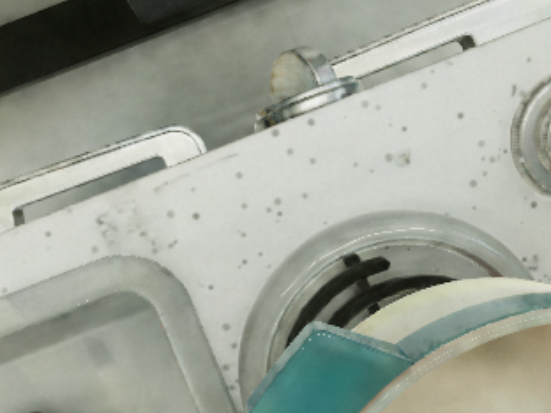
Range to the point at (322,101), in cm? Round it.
Maybe 28 centimetres.
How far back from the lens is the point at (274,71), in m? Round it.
I'd estimate 0.32 metres.
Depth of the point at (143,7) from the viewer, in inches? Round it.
I'd say 28 inches.
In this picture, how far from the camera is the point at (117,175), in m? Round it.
It's 0.81 metres away.
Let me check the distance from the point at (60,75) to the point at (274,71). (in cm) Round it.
Approximately 56 centimetres.
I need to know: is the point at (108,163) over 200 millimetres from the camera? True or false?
true
